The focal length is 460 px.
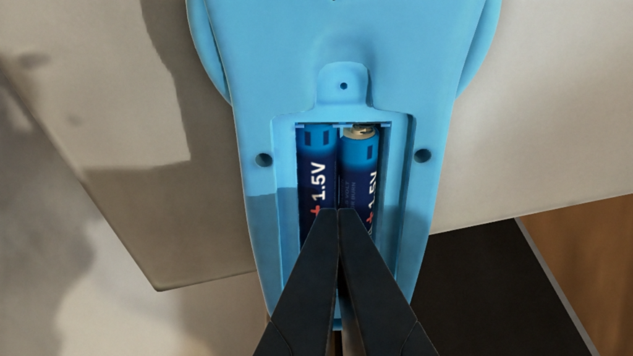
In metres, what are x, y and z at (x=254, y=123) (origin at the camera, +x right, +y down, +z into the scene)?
(-0.014, -0.013, 0.107)

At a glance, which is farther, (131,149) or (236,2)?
(131,149)

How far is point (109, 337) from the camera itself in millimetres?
231

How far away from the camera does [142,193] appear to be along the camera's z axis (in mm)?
155

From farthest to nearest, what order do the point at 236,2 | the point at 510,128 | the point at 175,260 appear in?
the point at 175,260
the point at 510,128
the point at 236,2

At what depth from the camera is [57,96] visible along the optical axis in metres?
0.134

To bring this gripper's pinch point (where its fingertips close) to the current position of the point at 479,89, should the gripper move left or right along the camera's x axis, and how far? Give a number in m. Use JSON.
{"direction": "right", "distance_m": 0.043}

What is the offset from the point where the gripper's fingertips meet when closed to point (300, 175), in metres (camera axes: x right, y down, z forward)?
(-0.009, -0.012, 0.006)

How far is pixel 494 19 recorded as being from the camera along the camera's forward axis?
0.099m

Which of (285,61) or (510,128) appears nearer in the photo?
(285,61)

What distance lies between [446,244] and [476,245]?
2.9 cm

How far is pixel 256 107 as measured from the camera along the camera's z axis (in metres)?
0.105

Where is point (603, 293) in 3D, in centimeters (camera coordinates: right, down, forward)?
(80.1, 32.3, 128.2)

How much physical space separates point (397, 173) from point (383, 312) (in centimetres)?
4.4

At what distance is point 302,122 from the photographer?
10.9 cm

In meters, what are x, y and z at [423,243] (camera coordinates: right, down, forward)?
(0.030, 0.019, 0.130)

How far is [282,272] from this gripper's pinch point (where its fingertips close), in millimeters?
33

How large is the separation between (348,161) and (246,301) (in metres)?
0.337

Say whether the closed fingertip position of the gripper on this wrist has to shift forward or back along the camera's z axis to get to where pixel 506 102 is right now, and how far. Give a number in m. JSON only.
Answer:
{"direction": "forward", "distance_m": 0.023}

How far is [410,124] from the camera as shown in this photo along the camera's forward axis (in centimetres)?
11.0

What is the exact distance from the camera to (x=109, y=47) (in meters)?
0.126

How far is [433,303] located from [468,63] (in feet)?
1.017

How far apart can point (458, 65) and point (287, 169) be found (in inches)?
1.88

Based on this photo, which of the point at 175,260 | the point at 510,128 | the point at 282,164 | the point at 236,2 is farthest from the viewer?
the point at 175,260

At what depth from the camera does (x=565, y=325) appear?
0.988 ft

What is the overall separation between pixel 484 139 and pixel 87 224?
197 mm
